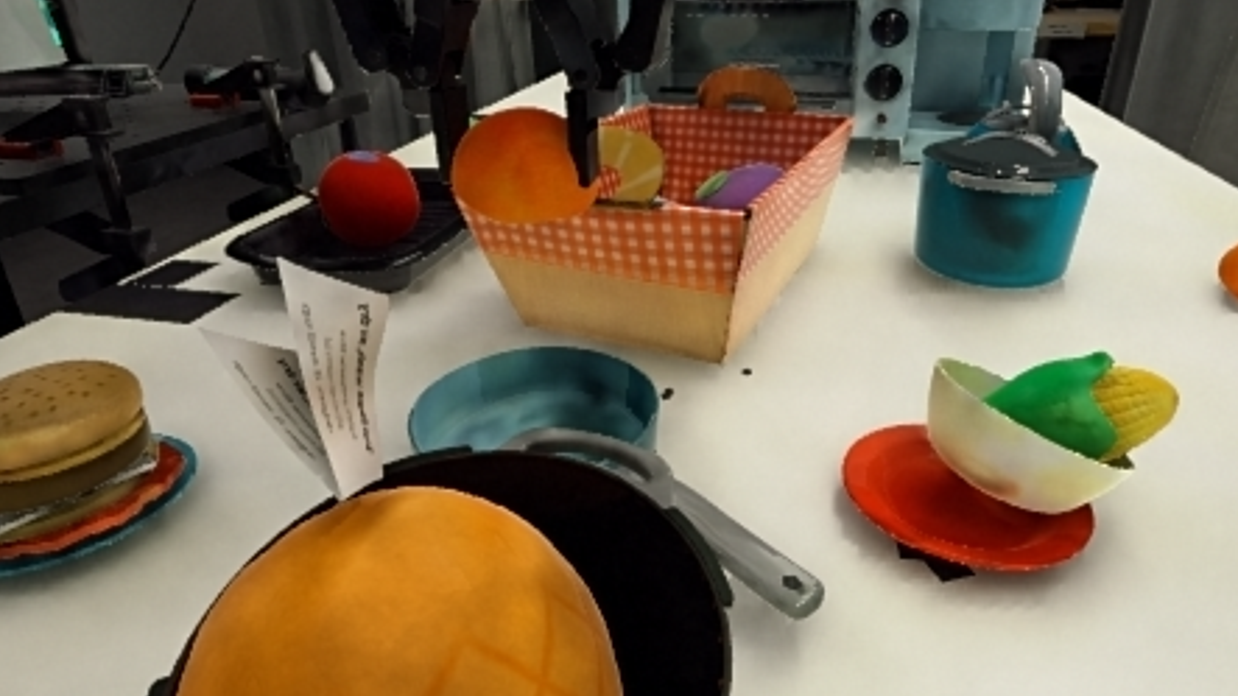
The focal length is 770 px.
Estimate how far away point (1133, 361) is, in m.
0.44
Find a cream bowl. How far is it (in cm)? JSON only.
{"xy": [1029, 473], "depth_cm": 28.5}
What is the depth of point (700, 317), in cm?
43.0
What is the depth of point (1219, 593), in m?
0.28
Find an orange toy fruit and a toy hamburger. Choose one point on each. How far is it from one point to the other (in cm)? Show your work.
Orange toy fruit: pixel (512, 185), depth ≈ 28.8 cm
Toy hamburger: pixel (34, 457), depth ≈ 28.5 cm
Gap across the image ≈ 20.2 cm
Depth gap = 28.8 − 28.5 = 0.3 cm
Distance = √(gap across the image² + depth gap²) = √(20.2² + 0.3²) = 20.2 cm
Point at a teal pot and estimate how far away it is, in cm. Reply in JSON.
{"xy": [962, 219], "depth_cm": 52.7}
